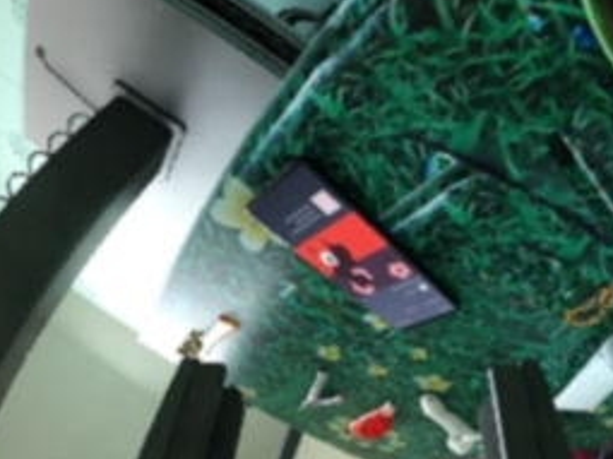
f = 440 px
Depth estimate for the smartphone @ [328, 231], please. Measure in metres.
approximately 0.299 metres
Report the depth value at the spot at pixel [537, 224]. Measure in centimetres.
approximately 23.6 centimetres
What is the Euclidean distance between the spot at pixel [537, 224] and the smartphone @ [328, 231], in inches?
approximately 5.4 inches
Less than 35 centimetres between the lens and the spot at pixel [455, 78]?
yes
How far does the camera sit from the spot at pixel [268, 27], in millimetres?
approximately 675 millimetres
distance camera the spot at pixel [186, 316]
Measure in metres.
approximately 0.514 metres
